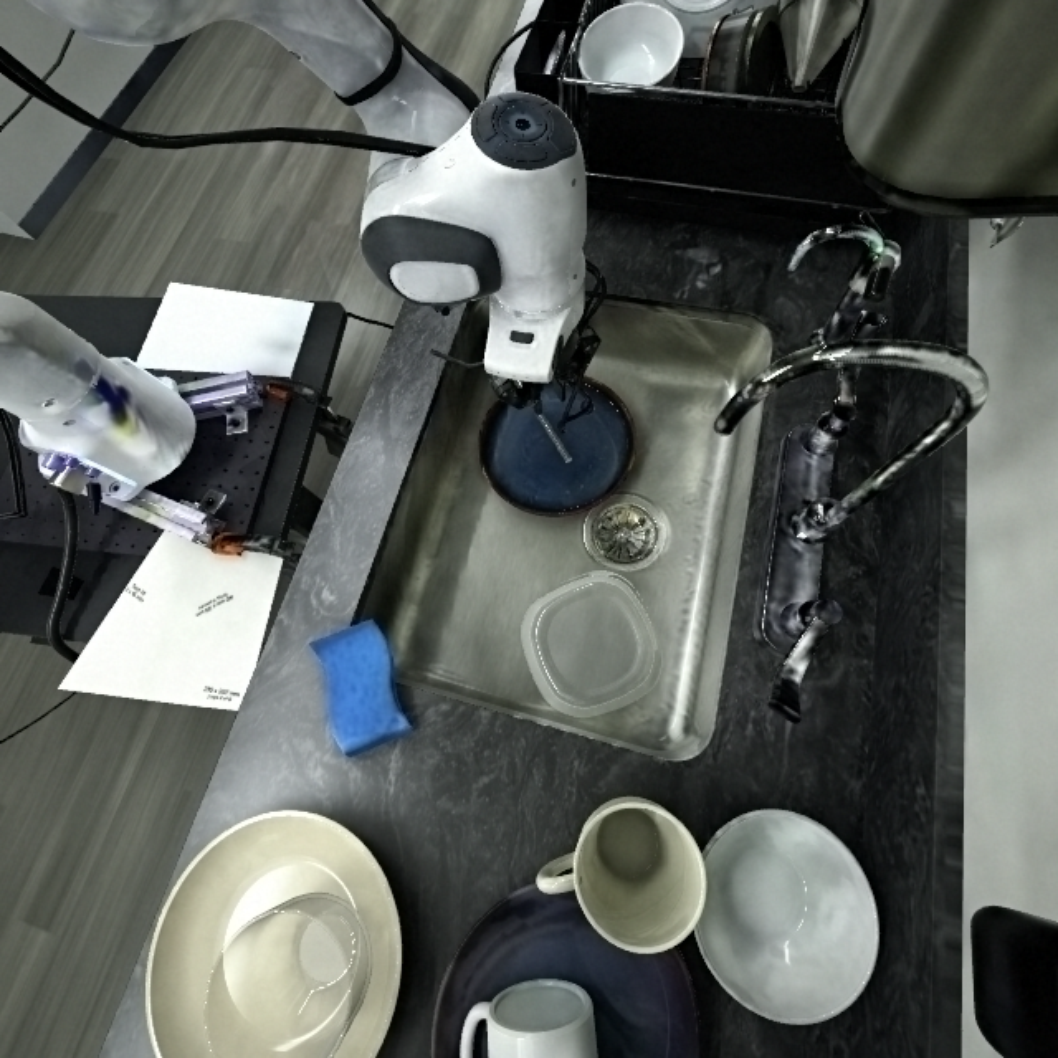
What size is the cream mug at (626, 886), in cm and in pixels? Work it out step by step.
Physical size: about 9.3 cm
Opposite edges: (595, 928), (677, 819)
Size in pixels = sqrt((677 - 595)^2 + (928 - 819)^2) = 136 px
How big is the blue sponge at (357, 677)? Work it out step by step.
Physical size: about 11.9 cm
Opposite edges: (344, 630), (376, 746)
Size in pixels = sqrt((376 - 344)^2 + (746 - 630)^2) = 120 px
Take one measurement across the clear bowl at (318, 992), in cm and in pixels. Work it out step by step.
Physical size: about 11.8 cm
Opposite edges: (210, 975), (369, 975)
Size in pixels = 369 - 210 = 159 px
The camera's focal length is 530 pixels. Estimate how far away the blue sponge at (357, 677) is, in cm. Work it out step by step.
Depth = focal length * physical size / size in pixels = 530 * 11.9 / 120 = 52.6 cm
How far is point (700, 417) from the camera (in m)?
0.756
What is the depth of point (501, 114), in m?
0.346
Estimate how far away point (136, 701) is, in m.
1.429
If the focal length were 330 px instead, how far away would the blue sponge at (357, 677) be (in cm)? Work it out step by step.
Depth = focal length * physical size / size in pixels = 330 * 11.9 / 120 = 32.7 cm
